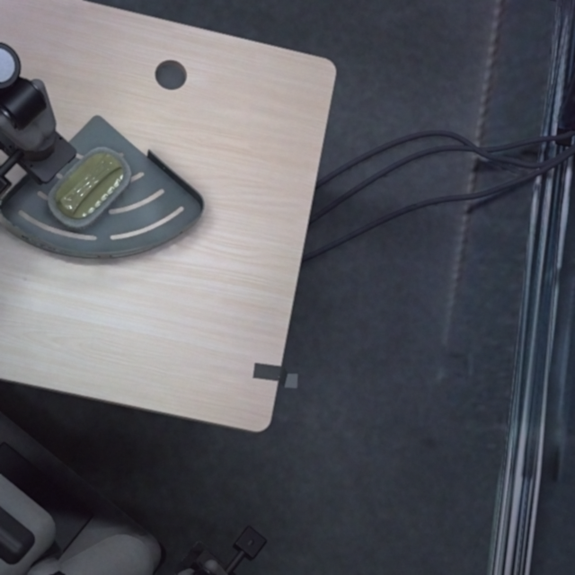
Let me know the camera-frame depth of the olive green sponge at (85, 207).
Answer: Its depth is about 2.15 m.
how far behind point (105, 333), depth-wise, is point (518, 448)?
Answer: Around 0.67 m deeper.
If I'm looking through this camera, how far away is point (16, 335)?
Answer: The depth is 2.13 m.
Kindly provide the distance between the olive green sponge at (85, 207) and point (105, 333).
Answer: roughly 0.19 m
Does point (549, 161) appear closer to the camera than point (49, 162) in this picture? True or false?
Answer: False.
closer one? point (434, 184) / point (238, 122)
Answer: Point (238, 122) is closest.
